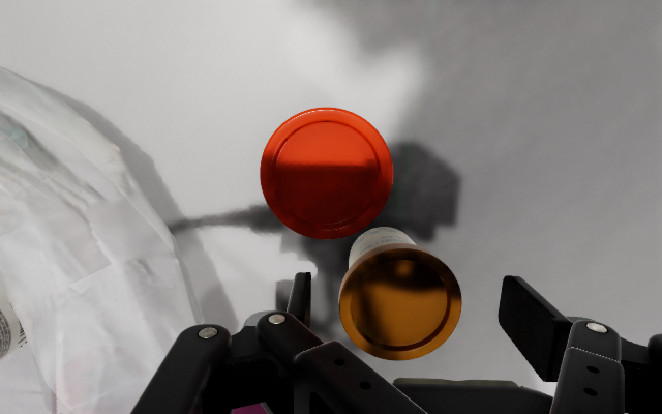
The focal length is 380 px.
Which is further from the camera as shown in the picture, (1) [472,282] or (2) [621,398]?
(1) [472,282]

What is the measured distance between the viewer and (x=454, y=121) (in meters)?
0.195

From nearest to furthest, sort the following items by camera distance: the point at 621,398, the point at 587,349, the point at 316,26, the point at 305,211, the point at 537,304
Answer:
the point at 621,398
the point at 587,349
the point at 537,304
the point at 305,211
the point at 316,26

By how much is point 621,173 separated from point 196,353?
22.0 cm

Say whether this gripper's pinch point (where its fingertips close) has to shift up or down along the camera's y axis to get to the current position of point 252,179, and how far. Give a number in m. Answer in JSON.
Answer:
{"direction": "up", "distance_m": 0.048}

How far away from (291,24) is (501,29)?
101 mm

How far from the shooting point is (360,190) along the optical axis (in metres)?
0.150

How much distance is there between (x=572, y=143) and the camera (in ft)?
0.649

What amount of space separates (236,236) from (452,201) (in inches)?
4.64

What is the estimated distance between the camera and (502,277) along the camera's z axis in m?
0.215

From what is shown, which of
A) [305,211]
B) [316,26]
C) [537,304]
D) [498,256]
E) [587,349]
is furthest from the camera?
[498,256]

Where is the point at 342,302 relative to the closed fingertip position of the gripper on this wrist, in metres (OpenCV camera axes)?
(-0.026, 0.006, -0.010)

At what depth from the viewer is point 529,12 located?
184 millimetres

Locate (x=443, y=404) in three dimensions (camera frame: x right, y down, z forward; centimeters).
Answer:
(2.5, 4.3, 8.4)

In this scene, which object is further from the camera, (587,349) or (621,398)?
(587,349)

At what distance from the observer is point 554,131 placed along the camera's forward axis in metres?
0.197

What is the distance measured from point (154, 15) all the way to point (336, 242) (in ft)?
0.471

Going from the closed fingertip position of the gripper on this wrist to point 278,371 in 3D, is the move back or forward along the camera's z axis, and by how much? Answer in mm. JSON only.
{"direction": "back", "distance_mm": 59}

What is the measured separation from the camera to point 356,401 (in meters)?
0.075

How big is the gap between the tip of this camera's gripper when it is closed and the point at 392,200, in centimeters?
5.3

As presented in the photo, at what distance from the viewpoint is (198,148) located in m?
0.198

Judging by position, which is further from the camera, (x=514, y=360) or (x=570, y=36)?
(x=514, y=360)

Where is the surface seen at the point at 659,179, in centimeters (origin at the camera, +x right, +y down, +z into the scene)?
(17.3, -1.4, 20.2)

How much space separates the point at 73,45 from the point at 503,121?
0.215 m

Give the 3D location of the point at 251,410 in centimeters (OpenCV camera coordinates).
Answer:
(-3.6, 9.2, 17.4)

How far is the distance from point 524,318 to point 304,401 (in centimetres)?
8.9

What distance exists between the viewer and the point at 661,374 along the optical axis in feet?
0.335
